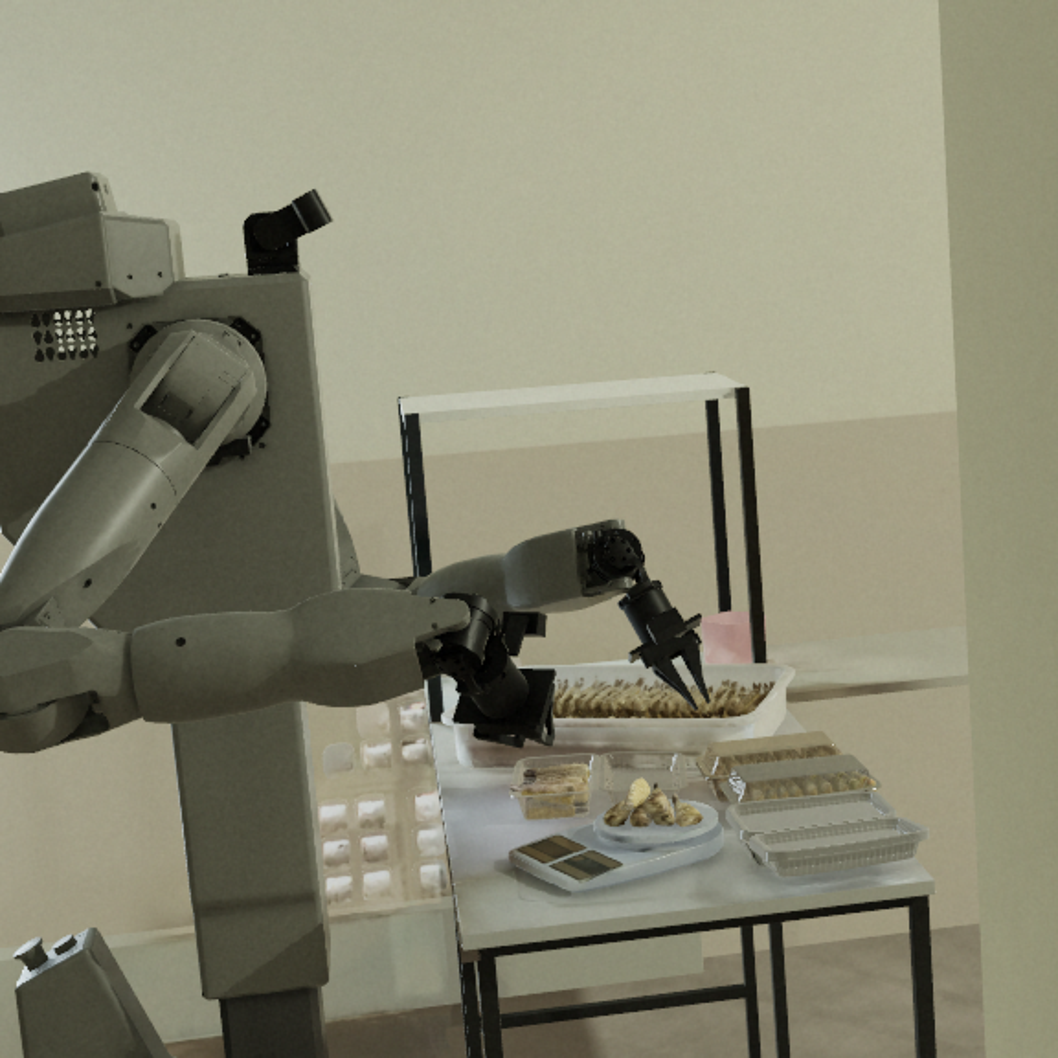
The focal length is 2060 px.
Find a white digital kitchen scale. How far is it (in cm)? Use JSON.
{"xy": [555, 864], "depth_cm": 237.3}
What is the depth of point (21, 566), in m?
2.087
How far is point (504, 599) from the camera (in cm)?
269.0
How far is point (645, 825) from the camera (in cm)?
241.6
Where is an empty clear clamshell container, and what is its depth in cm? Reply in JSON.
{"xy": [855, 816], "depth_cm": 242.6}
